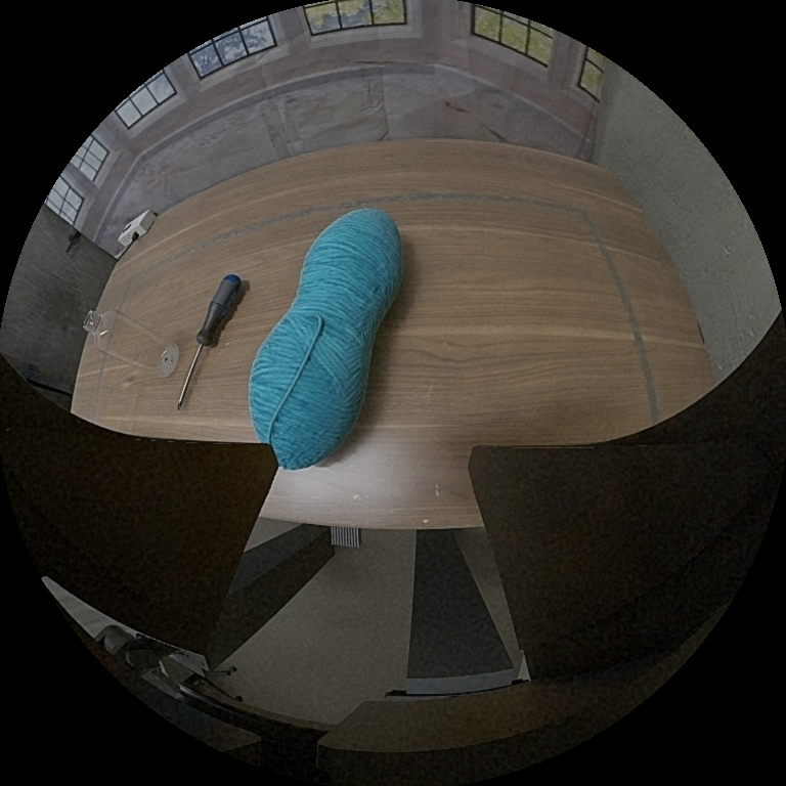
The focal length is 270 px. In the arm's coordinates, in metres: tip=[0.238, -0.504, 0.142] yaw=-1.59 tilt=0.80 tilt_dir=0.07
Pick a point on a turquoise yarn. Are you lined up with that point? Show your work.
Turquoise yarn: at (320, 368)
Where the gripper would land if it went straight down: (401, 457)
Gap right in the image ~ -0.059 m
Gap up in the image ~ 0.070 m
Image right, in the arm's axes = (cos(yaw), sin(yaw)) = (cos(-1.59), sin(-1.59)) = (-0.019, -1.000)
Image up, in the arm's axes = (-sin(yaw), cos(yaw)) = (1.000, -0.019)
Move = gap right * image right + gap up * image up = -0.059 * (-0.019, -1.000) + 0.070 * (1.000, -0.019) = (0.071, 0.058) m
Target = tip + move = (0.238, -0.504) + (0.071, 0.058) = (0.309, -0.446) m
Distance to move = sqrt(0.071**2 + 0.058**2) = 0.092 m
Lined up (within 0.02 m)? 0.092 >= 0.02, so no
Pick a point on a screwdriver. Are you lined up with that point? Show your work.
Screwdriver: at (233, 286)
Where the gripper would land if it went straight down: (401, 457)
Gap right in the image ~ -0.237 m
Gap up in the image ~ 0.227 m
Image right, in the arm's axes = (cos(yaw), sin(yaw)) = (cos(-1.59), sin(-1.59)) = (-0.019, -1.000)
Image up, in the arm's axes = (-sin(yaw), cos(yaw)) = (1.000, -0.019)
Move = gap right * image right + gap up * image up = -0.237 * (-0.019, -1.000) + 0.227 * (1.000, -0.019) = (0.232, 0.233) m
Target = tip + move = (0.238, -0.504) + (0.232, 0.233) = (0.470, -0.271) m
Distance to move = sqrt(0.232**2 + 0.233**2) = 0.329 m
Lined up (within 0.02 m)? 0.329 >= 0.02, so no
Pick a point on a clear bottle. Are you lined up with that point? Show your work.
Clear bottle: at (139, 344)
Where the gripper would land if it went straight down: (401, 457)
Gap right in the image ~ -0.350 m
Gap up in the image ~ 0.125 m
Image right, in the arm's axes = (cos(yaw), sin(yaw)) = (cos(-1.59), sin(-1.59)) = (-0.019, -1.000)
Image up, in the arm's axes = (-sin(yaw), cos(yaw)) = (1.000, -0.019)
Move = gap right * image right + gap up * image up = -0.350 * (-0.019, -1.000) + 0.125 * (1.000, -0.019) = (0.132, 0.348) m
Target = tip + move = (0.238, -0.504) + (0.132, 0.348) = (0.370, -0.156) m
Distance to move = sqrt(0.132**2 + 0.348**2) = 0.372 m
Lined up (within 0.02 m)? 0.372 >= 0.02, so no
